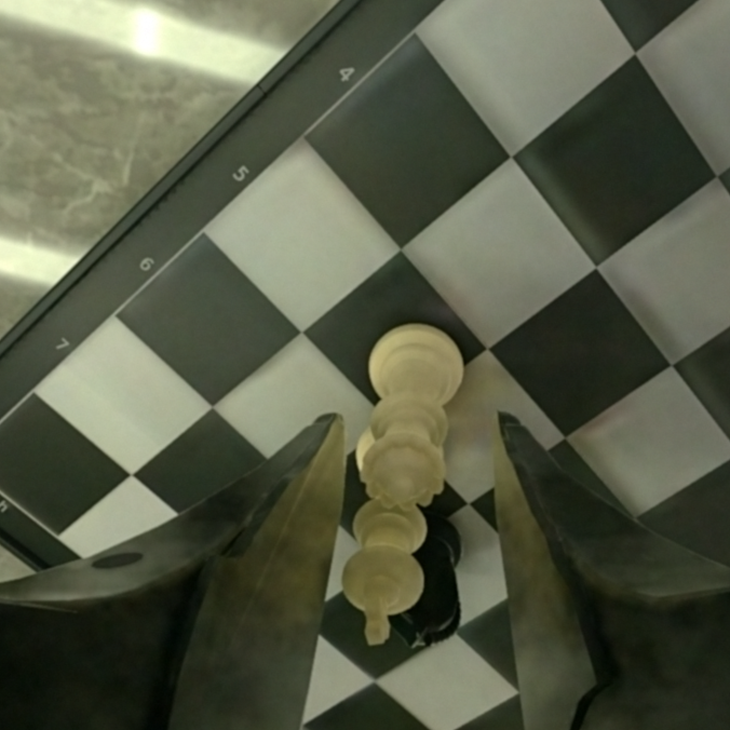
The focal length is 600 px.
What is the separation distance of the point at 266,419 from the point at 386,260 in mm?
59

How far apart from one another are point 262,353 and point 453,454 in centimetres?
6.1

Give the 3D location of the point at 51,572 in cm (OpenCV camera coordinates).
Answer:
(-3.3, 2.2, 7.0)

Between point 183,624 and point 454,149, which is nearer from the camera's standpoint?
point 183,624

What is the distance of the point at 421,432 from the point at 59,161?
0.13 metres

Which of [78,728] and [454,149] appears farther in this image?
[454,149]

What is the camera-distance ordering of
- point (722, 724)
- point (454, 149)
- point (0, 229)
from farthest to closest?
1. point (0, 229)
2. point (454, 149)
3. point (722, 724)

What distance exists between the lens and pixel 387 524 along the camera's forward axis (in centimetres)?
13.8

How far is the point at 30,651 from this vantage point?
0.05 metres

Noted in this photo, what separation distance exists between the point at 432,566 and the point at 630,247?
0.10 meters

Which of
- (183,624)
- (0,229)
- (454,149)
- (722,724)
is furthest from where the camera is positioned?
(0,229)

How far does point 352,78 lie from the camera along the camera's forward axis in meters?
0.14

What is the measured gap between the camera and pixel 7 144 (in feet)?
0.58

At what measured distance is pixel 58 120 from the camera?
172 millimetres

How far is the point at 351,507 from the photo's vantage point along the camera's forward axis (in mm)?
186

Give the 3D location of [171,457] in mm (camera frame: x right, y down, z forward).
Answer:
(-55, 27, 186)

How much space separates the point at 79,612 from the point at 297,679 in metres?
0.07

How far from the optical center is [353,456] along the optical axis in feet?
0.59

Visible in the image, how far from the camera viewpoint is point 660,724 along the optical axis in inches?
1.83

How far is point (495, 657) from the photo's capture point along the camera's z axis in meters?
0.20

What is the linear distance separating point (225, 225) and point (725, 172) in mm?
124

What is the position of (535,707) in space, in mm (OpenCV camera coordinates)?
(28, 56, 99)

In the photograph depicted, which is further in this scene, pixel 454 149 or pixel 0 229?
pixel 0 229
